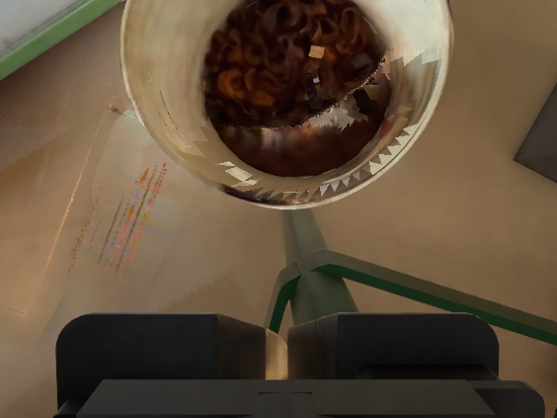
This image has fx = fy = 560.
Operator: Depth of the point at x=202, y=174 from the viewer?
Robot: 17.3 in.
Operator: Between the white bucket near x=168, y=21 and the point at x=326, y=148, which is further from where the shot was taken?
Robot: The point at x=326, y=148.
Operator: distance from camera to the point at x=198, y=125?
Robot: 22.4 in.
Operator: From where the camera is, is the point at x=456, y=341 the more distant one compared to the point at x=309, y=39?
Robot: No.
Operator: The point at x=386, y=286 and the point at x=99, y=336: which one is nearer to the camera?
Robot: The point at x=99, y=336.
